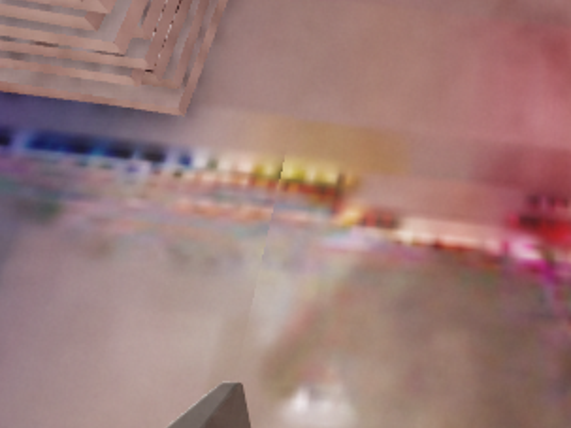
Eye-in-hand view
**Measured from the camera, is the spot at pixel (213, 411) farther than the spot at pixel (63, 72)?
Options: No | Yes**
No

**Measured from the camera, is the spot at pixel (232, 408) farther than the spot at pixel (181, 102)?
Options: Yes | No**
No

**Could you work out the distance between the spot at pixel (213, 411) and the spot at pixel (181, 102)?
Options: 55 centimeters | 95 centimeters | 278 centimeters | 162 centimeters**
55 centimeters

**In this image, is the spot at pixel (16, 70) over 46 centimeters away from the camera?
Options: Yes | No**
Yes

**What is the Euclidean distance between the spot at pixel (63, 72) and the spot at pixel (16, 70)?
Options: 18 centimeters | 5 centimeters | 3 centimeters | 10 centimeters**
10 centimeters

